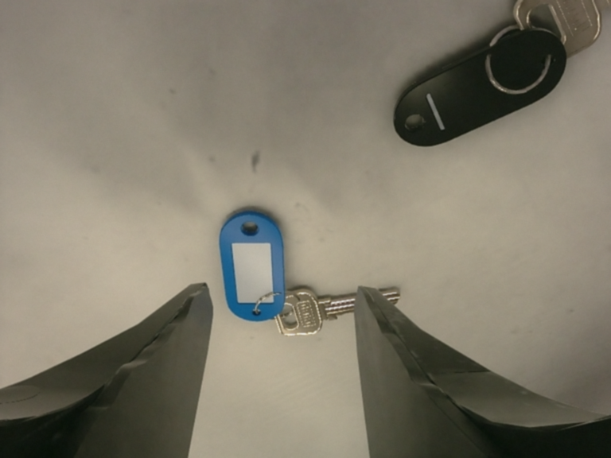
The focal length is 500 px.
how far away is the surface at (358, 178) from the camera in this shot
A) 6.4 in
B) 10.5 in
A)
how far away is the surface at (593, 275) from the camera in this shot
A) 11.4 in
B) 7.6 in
B)
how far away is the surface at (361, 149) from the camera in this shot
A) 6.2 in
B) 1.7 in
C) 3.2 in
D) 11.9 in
A)
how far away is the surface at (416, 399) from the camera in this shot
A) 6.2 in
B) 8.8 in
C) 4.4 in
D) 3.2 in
D)
